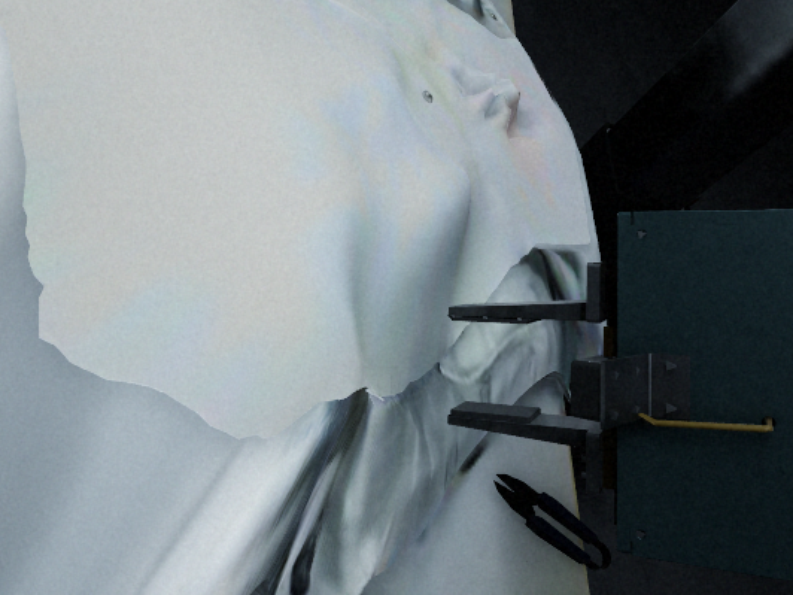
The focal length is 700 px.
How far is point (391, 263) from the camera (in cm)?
38.6
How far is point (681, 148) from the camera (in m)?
0.920
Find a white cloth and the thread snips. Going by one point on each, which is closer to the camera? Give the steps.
White cloth: at (245, 93), depth ≈ 35.5 cm
Thread snips: at (519, 500), depth ≈ 51.5 cm
Depths: 35.5 < 51.5
Answer: white cloth
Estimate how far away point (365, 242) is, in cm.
36.4
